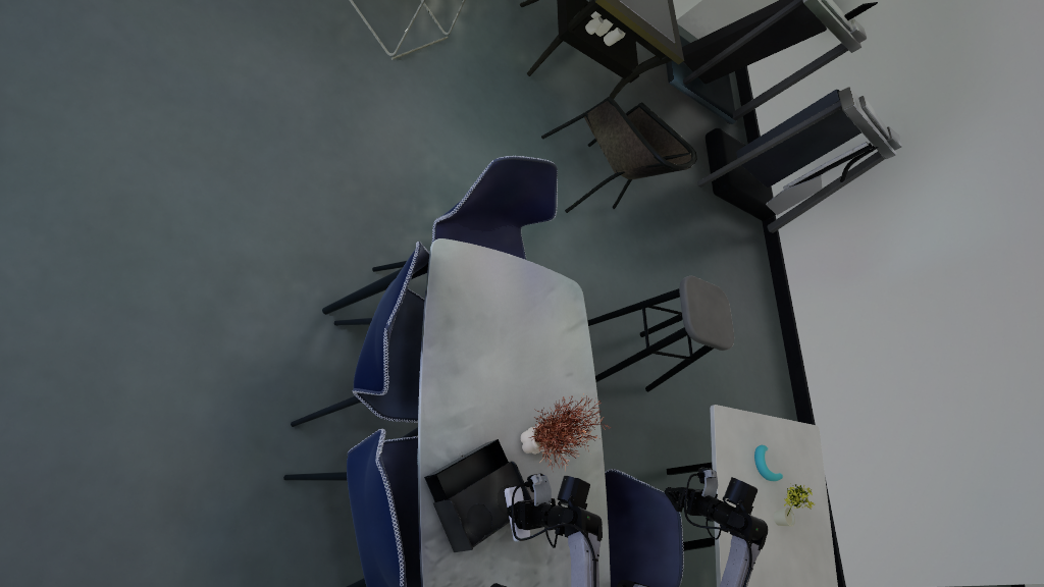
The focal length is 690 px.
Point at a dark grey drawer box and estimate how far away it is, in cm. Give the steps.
Position in the image: (474, 489)
Opposite edges: (437, 513), (521, 477)
Apparent span = √((521 - 437)² + (513 - 477)²) = 91 px
True span ≈ 25.9 cm
Distance = focal length × true span / apparent span = 690 × 25.9 / 91 = 196.4 cm
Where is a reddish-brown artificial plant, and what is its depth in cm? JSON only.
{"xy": [563, 428], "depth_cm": 201.4}
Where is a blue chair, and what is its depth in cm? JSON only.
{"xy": [383, 382], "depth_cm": 191.3}
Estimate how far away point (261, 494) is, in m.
2.230
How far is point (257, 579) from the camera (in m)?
2.139
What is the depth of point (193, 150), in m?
2.475
